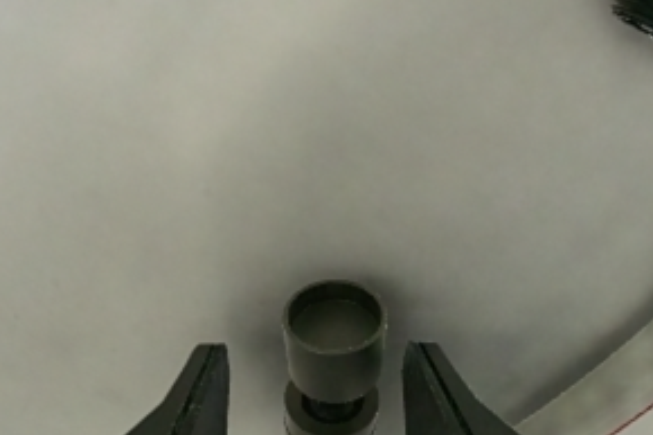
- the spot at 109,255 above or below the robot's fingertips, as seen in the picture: Above
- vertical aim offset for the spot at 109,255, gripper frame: Up by 4 centimetres
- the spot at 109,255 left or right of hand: Left
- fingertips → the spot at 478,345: 5 centimetres
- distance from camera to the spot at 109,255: 11 centimetres
